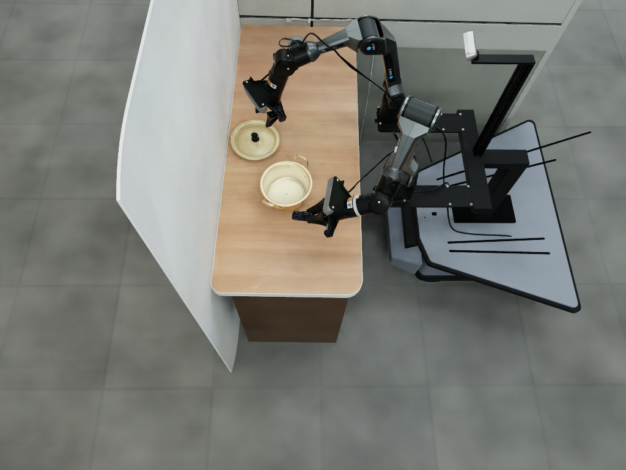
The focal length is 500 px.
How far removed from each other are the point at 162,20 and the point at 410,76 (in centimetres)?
149.2

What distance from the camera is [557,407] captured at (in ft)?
6.800

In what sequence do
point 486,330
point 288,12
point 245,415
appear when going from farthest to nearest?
point 486,330 → point 245,415 → point 288,12

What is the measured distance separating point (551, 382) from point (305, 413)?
1.051 m

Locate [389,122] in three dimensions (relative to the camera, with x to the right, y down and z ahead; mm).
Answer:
(267, -390, 1736)

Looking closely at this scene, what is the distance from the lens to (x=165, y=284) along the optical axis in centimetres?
226.3

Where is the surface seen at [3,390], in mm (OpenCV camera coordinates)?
(-1266, 638, 2047)

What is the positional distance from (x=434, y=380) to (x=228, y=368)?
0.865m

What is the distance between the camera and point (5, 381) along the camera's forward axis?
2.063 metres

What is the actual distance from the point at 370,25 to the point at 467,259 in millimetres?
1046

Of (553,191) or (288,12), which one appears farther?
(553,191)

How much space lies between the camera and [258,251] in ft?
5.045

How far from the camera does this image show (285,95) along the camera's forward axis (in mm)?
1806

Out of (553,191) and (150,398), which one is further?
(553,191)

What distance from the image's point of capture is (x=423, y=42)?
2030 mm

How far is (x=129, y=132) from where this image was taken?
78.1cm

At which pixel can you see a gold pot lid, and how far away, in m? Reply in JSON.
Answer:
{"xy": [246, 145], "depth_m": 1.694}

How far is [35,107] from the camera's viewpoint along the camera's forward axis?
8.775ft
